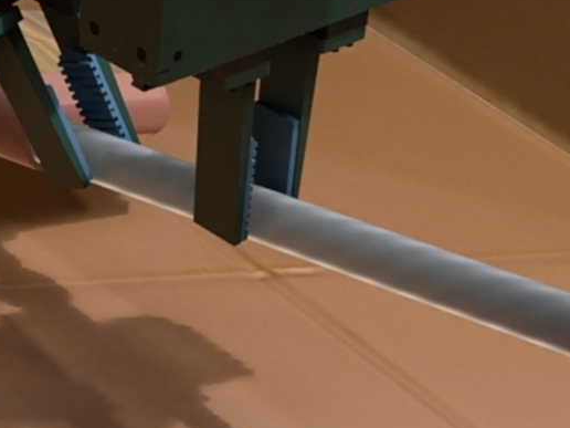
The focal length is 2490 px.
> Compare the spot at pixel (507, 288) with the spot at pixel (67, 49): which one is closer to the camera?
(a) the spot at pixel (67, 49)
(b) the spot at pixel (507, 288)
(b) the spot at pixel (507, 288)
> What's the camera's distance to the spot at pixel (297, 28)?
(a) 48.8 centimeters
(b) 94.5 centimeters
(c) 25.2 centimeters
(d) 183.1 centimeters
(b) 94.5 centimeters
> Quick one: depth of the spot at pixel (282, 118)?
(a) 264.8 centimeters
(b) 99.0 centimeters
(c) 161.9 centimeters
(b) 99.0 centimeters
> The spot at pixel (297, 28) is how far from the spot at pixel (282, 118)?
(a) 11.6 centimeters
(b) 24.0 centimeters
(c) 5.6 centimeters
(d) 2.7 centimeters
(c) 5.6 centimeters
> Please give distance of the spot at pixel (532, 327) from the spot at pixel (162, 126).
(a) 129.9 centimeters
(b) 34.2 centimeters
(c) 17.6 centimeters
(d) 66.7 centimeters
(b) 34.2 centimeters
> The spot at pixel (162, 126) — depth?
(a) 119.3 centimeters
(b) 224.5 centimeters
(a) 119.3 centimeters
